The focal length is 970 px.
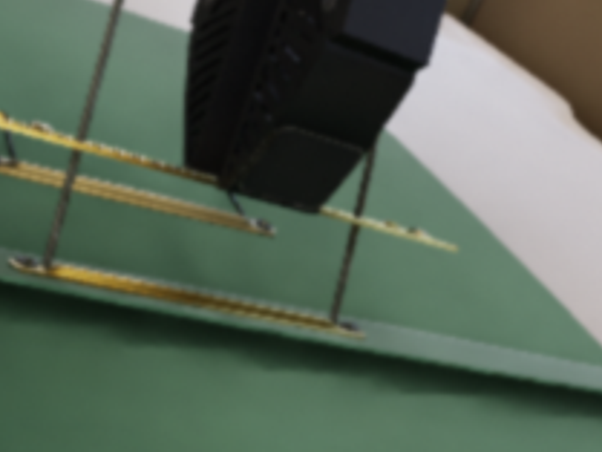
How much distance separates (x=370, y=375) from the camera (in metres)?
0.265

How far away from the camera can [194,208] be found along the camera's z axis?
303mm

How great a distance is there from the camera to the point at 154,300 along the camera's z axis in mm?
229

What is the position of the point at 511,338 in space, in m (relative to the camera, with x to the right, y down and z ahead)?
(0.069, 0.037, 0.333)

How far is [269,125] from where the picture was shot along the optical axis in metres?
0.220

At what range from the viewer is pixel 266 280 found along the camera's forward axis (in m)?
0.287

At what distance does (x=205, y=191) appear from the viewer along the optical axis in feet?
1.063

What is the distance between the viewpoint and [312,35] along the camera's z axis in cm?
21.6

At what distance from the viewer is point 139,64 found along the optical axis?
413 millimetres

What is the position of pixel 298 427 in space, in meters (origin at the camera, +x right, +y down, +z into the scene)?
(-0.001, 0.047, 0.227)

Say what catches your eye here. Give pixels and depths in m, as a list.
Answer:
- gold metal clip strip (38, 128): 0.212 m
